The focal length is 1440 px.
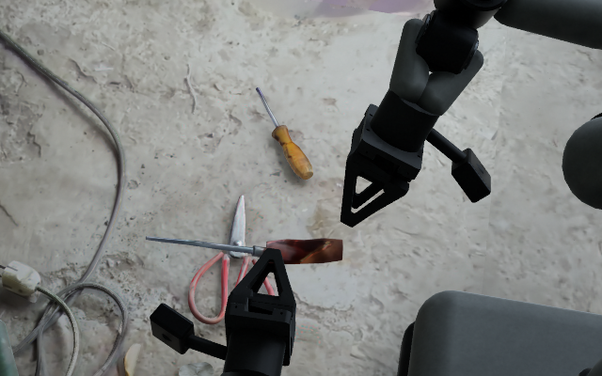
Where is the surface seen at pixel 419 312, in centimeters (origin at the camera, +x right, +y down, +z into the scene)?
(12.7, 13.3, 154.0)

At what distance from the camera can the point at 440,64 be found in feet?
4.608

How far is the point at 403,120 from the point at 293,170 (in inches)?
18.53

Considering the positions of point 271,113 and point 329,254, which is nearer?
point 329,254

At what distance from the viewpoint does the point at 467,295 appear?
1.532m

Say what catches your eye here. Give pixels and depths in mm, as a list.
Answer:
- red handled scissors (226, 264): 1760 mm
- orange screwdriver (300, 165): 1851 mm
- red screwdriver (294, 247): 1497 mm
- grey-beige power cord (28, 285): 1696 mm
- small curved scrap (131, 367): 1669 mm

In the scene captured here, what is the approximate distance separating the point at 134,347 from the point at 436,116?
0.501 m

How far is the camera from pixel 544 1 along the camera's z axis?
1405mm

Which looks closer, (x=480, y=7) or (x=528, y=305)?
(x=480, y=7)

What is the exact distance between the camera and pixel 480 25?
1.432 m

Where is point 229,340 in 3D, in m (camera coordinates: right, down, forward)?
(-0.072, 0.153, 1.445)

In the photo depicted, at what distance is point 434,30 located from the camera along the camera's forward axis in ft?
4.576

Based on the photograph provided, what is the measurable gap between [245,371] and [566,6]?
475 mm

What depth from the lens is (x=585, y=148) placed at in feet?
4.070

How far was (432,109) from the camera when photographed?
1.403 m

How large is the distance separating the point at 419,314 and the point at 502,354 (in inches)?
4.16

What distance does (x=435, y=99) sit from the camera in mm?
1399

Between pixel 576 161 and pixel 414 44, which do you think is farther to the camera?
pixel 414 44
